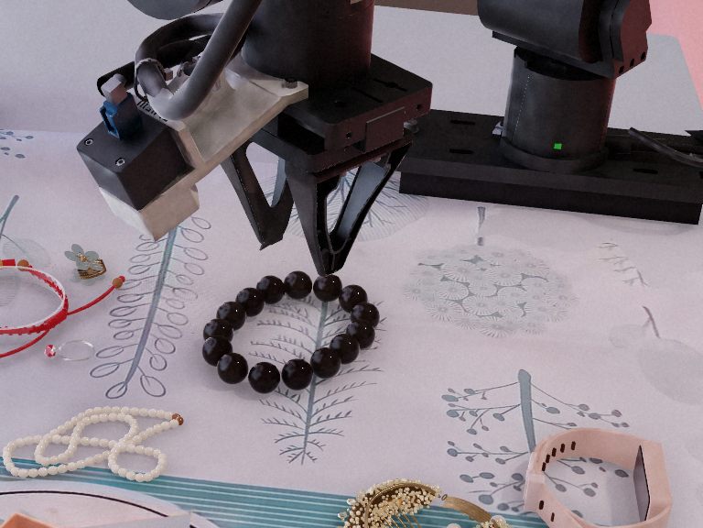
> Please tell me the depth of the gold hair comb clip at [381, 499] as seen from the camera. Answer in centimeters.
65.0 centimetres
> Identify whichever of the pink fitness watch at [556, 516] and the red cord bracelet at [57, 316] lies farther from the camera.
the red cord bracelet
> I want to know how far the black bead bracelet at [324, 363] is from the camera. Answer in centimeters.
73.6 centimetres
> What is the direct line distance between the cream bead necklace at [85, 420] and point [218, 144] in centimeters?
15.6 centimetres
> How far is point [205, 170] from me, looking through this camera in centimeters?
62.8 centimetres
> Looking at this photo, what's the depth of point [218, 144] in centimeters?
62.8 centimetres
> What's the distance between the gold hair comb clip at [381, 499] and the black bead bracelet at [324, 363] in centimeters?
10.4 centimetres
